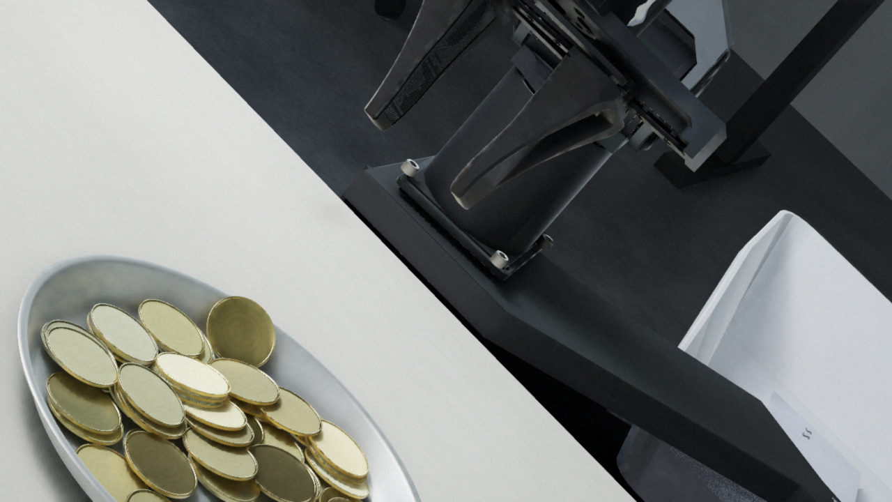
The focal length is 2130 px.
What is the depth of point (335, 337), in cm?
102.3
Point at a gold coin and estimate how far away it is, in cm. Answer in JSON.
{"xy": [152, 400], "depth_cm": 84.8}
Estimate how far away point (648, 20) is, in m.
0.84
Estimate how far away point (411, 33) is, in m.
0.84
